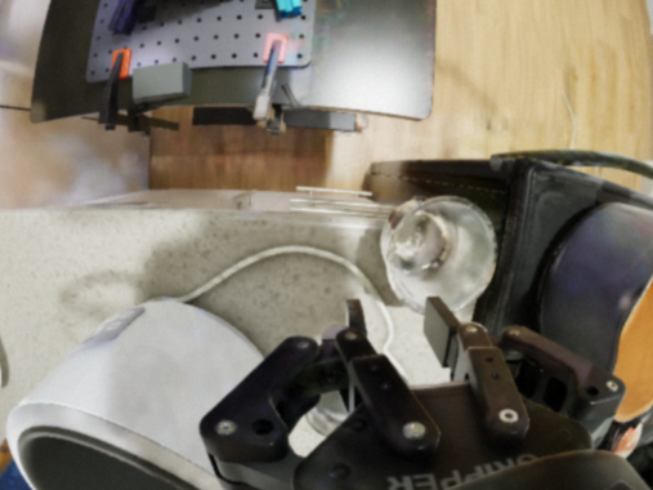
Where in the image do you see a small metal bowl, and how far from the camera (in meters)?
(444, 234), 0.340 meters

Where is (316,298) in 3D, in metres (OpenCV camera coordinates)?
(-0.011, 0.058, 0.352)

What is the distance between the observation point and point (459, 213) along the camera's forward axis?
0.300 meters

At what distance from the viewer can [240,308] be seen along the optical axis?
1.150 feet

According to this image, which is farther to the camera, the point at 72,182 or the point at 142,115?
the point at 72,182

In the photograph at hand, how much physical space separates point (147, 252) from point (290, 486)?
1.089 feet

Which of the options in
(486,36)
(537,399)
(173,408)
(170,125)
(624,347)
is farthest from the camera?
(486,36)

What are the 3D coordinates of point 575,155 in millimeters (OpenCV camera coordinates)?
(337, -127, 342)

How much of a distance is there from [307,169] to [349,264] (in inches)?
36.43

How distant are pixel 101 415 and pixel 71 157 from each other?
2.398 feet

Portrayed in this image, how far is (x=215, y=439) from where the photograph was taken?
0.225ft

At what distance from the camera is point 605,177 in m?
1.267

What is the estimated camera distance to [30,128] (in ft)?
1.444

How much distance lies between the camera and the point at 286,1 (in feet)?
0.967

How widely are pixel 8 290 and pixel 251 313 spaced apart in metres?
0.407

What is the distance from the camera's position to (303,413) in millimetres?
111

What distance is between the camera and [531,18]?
3.516ft

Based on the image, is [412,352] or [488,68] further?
[488,68]
